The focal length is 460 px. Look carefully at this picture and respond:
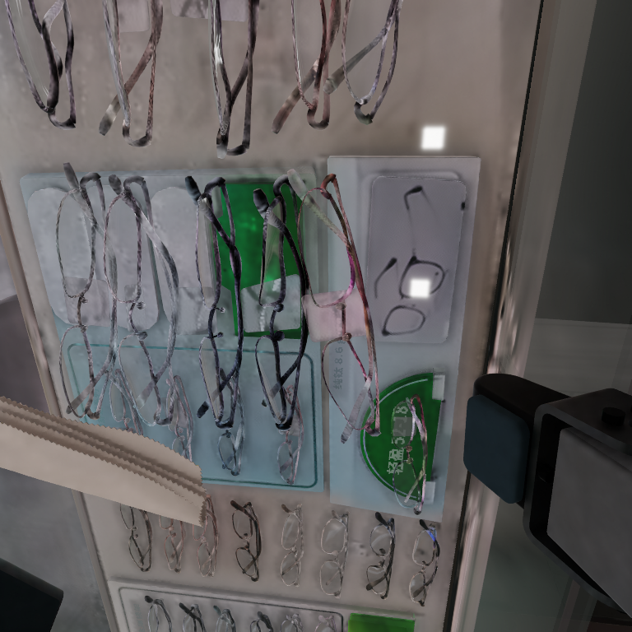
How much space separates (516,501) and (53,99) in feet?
0.717

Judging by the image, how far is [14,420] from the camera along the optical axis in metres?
0.286

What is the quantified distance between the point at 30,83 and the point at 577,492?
223 millimetres

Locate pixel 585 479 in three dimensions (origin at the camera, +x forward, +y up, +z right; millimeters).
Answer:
(90, -32, 52)

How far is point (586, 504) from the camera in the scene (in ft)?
0.296

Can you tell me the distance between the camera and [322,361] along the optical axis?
22.3 centimetres

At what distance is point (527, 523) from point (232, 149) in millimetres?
174

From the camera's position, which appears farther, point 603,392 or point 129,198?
point 129,198

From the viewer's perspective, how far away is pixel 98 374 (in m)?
0.258

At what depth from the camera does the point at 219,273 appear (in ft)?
0.739

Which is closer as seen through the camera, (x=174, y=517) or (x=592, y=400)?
(x=592, y=400)

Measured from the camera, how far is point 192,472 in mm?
293

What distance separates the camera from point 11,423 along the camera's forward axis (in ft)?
0.941

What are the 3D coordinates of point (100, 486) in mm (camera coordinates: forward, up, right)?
(295, -109, -138)

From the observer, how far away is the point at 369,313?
0.234 metres

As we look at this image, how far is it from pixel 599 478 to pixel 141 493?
273mm

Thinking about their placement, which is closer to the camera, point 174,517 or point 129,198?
point 129,198
